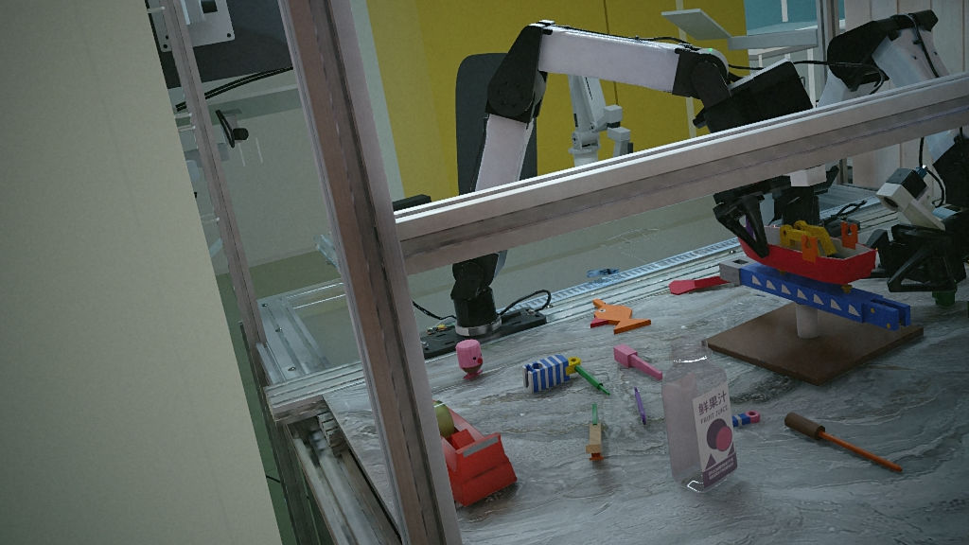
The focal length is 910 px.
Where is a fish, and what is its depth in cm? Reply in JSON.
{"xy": [605, 309], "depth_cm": 137.4}
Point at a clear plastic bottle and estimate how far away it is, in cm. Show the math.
Pixel: (692, 434)
Edges: (687, 334), (707, 491)
Size in the image = sqrt((707 - 687)^2 + (491 - 334)^2) = 158 px
Physical size ≈ 15.1 cm
Depth = focal length * physical size / size in the image = 910 * 15.1 / 158 = 87.0 cm
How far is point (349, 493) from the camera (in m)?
1.079
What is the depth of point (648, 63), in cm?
115.9
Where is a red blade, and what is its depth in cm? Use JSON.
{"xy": [674, 285], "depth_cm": 141.8}
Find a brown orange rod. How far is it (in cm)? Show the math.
Pixel: (808, 430)
Edges: (785, 417), (901, 471)
Size in the image = sqrt((901 - 785)^2 + (471 - 417)^2) = 128 px
Physical size ≈ 13.0 cm
Depth = focal length * physical size / size in the image = 910 * 13.0 / 128 = 92.4 cm
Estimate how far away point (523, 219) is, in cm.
50.9
